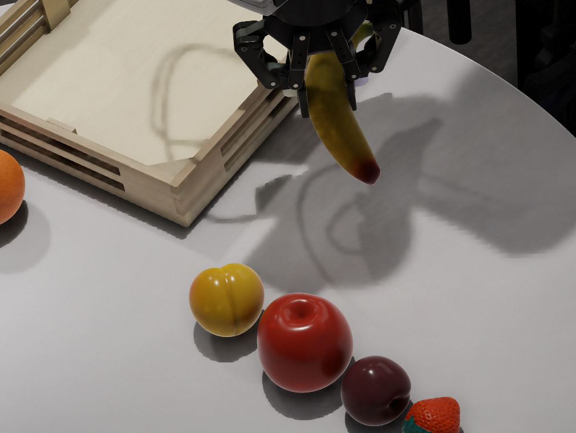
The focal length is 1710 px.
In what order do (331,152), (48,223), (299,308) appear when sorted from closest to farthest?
(299,308) < (331,152) < (48,223)

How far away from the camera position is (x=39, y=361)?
1401mm

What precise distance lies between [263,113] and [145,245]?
0.159 metres

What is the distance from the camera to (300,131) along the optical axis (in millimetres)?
1536

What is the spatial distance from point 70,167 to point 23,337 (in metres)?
0.180

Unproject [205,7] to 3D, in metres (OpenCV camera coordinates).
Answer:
(-0.080, -0.202, 1.657)

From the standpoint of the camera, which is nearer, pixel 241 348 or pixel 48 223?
pixel 241 348

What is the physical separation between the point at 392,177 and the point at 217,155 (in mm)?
153

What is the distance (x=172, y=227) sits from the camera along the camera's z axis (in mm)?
1479

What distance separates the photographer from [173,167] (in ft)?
4.768

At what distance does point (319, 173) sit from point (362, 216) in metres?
0.066

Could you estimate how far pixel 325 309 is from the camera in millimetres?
1314

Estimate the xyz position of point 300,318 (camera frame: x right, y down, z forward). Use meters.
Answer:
(0.010, 0.078, 1.318)

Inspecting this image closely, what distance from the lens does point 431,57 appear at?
5.175ft

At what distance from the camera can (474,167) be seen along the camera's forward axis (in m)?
1.482

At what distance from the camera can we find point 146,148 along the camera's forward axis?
5.054ft

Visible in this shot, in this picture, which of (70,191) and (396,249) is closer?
(396,249)
